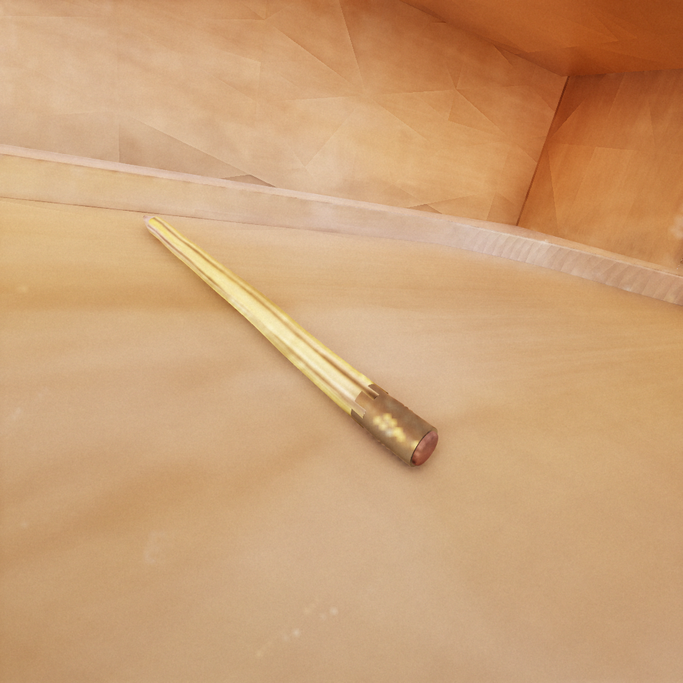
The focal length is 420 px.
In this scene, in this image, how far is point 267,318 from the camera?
0.102 meters

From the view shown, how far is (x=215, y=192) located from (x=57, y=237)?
3.70 inches

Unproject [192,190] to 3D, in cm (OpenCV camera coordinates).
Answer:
(-7.8, -7.9, 21.8)

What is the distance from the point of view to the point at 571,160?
35.6 centimetres

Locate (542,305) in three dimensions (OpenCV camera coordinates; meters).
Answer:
(0.093, -0.017, 0.194)

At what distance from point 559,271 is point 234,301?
269 mm

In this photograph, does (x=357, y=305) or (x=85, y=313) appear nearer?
(x=85, y=313)

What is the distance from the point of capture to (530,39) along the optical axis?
285 millimetres

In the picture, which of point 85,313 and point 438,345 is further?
point 438,345

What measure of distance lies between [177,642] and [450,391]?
7.2 centimetres

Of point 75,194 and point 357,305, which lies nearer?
point 357,305

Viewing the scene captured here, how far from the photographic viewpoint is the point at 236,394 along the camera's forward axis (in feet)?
0.256

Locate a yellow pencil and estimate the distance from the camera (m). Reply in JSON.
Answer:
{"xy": [331, 377], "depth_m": 0.083}

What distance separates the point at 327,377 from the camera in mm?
83

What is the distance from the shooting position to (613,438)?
9.0 centimetres

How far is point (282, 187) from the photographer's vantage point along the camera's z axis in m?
0.283

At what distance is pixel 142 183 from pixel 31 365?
0.161 meters

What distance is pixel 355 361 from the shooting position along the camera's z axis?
0.331 feet
